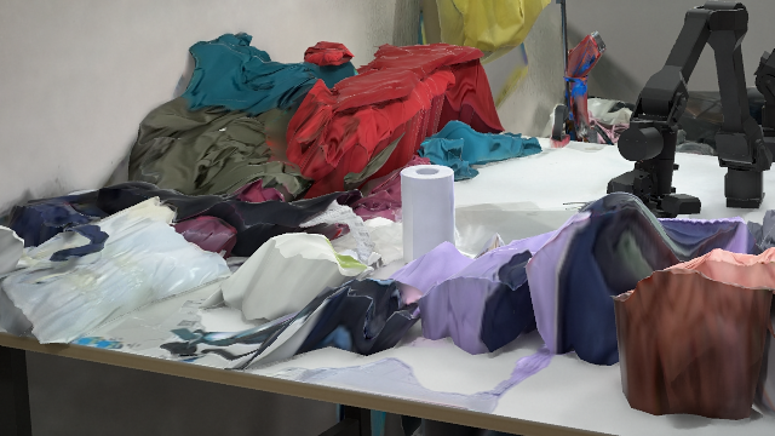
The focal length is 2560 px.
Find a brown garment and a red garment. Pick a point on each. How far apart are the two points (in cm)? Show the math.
Brown garment: at (710, 332), depth ≈ 365.3 cm
Red garment: at (390, 74), depth ≈ 503.4 cm
Gap in the image plane ≈ 63.5 cm
Depth gap = 503.4 − 365.3 = 138.1 cm
Straight-line distance = √(gap in the image plane² + depth gap²) = √(63.5² + 138.1²) = 152.0 cm
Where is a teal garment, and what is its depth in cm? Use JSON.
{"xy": [466, 142], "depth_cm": 506.6}
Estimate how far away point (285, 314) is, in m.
4.18
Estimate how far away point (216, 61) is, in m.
5.01
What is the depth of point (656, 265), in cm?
393.2
